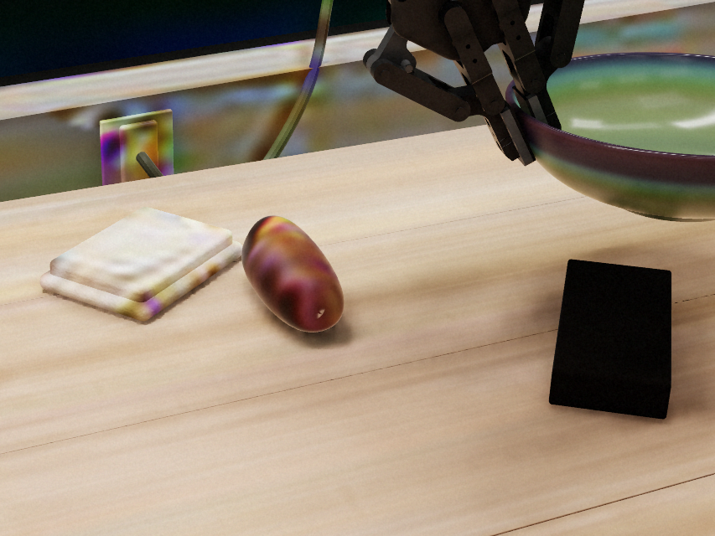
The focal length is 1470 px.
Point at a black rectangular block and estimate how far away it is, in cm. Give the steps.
Pixel: (611, 337)
Endpoints: (557, 331), (671, 345)
Span in pixels = sqrt((671 - 557)^2 + (345 - 331)^2) = 115 px
Real span: about 6.1 cm
Depth = focal length * real span / span in pixels = 1470 * 6.1 / 115 = 78.0 cm
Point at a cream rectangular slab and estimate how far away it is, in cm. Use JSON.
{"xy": [137, 270], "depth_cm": 87.5}
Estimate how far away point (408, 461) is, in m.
0.74
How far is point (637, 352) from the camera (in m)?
0.79
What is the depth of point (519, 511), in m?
0.70
